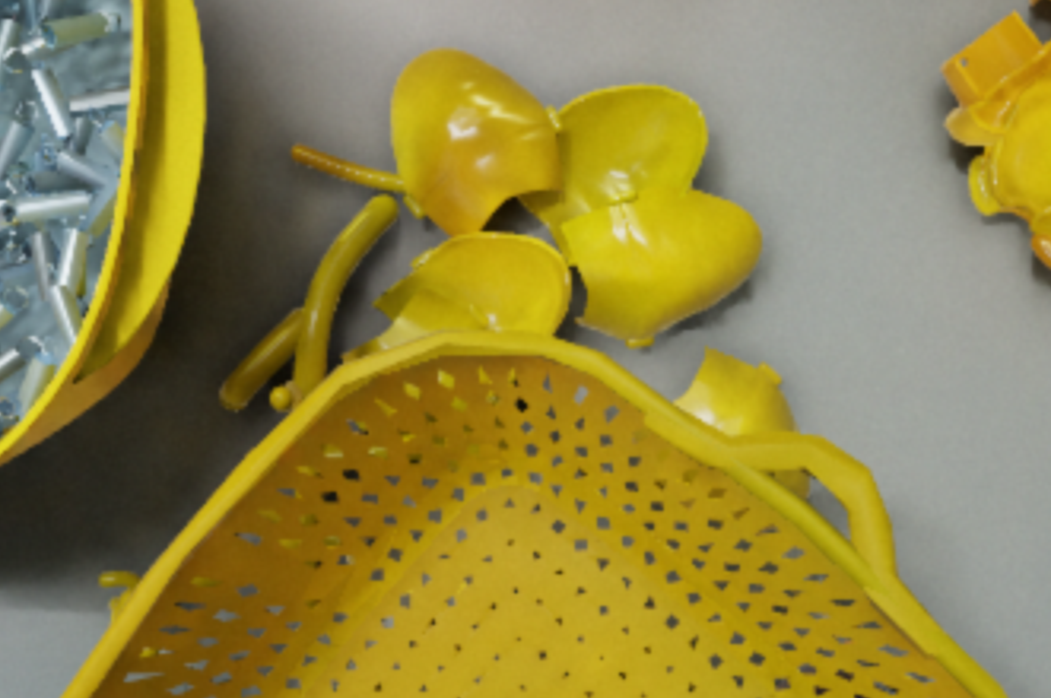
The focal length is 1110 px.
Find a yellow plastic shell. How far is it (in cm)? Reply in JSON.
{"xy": [620, 245], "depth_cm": 25.1}
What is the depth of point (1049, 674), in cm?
28.2
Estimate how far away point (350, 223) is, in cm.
26.6
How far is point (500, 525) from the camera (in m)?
0.28
